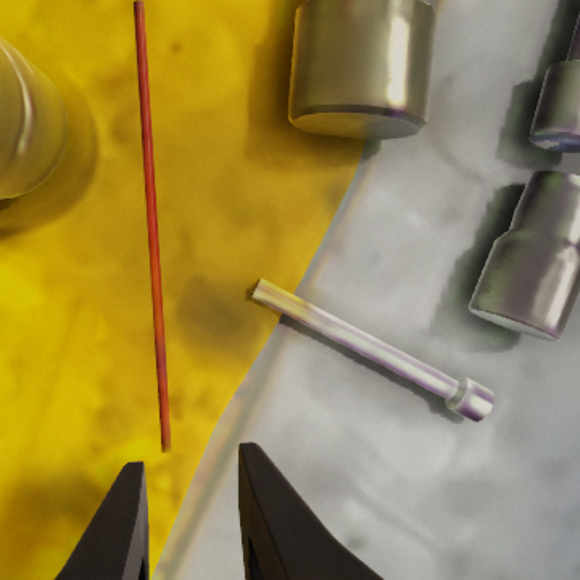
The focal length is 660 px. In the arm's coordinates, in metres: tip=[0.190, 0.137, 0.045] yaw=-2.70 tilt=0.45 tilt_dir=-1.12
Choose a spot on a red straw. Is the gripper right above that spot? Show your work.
Red straw: pixel (160, 348)
Spot straight below the gripper: (188, 419)
Error right in the image ≈ -0.006 m
Error up in the image ≈ 0.016 m
Image right, in the arm's axes = (cos(yaw), sin(yaw)) = (cos(-2.70), sin(-2.70)) = (-0.904, -0.427)
Image up, in the arm's axes = (-sin(yaw), cos(yaw)) = (0.427, -0.904)
Move = error right × image right + error up × image up = -0.006 × (-0.904, -0.427) + 0.016 × (0.427, -0.904) = (0.012, -0.012) m
Goal = tip + move = (0.190, 0.137) + (0.012, -0.012) = (0.202, 0.125) m
Distance to move = √(0.012² + (-0.012)²) = 0.017 m
Lined up (within 0.02 m)? 0.017 < 0.02, so yes
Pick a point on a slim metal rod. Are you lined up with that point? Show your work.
Slim metal rod: pixel (458, 390)
Spot straight below the gripper: (188, 419)
Error right in the image ≈ 0.063 m
Error up in the image ≈ 0.005 m
Image right, in the arm's axes = (cos(yaw), sin(yaw)) = (cos(-2.70), sin(-2.70)) = (-0.904, -0.427)
Image up, in the arm's axes = (-sin(yaw), cos(yaw)) = (0.427, -0.904)
Move = error right × image right + error up × image up = 0.063 × (-0.904, -0.427) + 0.005 × (0.427, -0.904) = (-0.055, -0.031) m
Goal = tip + move = (0.190, 0.137) + (-0.055, -0.031) = (0.135, 0.106) m
Distance to move = √((-0.055)² + (-0.031)²) = 0.063 m
Lined up (within 0.02 m)? 0.063 ≥ 0.02, so no
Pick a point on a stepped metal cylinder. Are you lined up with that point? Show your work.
Stepped metal cylinder: pixel (532, 297)
Spot straight below the gripper: (188, 419)
Error right in the image ≈ 0.073 m
Error up in the image ≈ 0.026 m
Image right, in the arm's axes = (cos(yaw), sin(yaw)) = (cos(-2.70), sin(-2.70)) = (-0.904, -0.427)
Image up, in the arm's axes = (-sin(yaw), cos(yaw)) = (0.427, -0.904)
Move = error right × image right + error up × image up = 0.073 × (-0.904, -0.427) + 0.026 × (0.427, -0.904) = (-0.055, -0.055) m
Goal = tip + move = (0.190, 0.137) + (-0.055, -0.055) = (0.135, 0.082) m
Distance to move = √((-0.055)² + (-0.055)²) = 0.078 m
Lined up (within 0.02 m)? 0.078 ≥ 0.02, so no
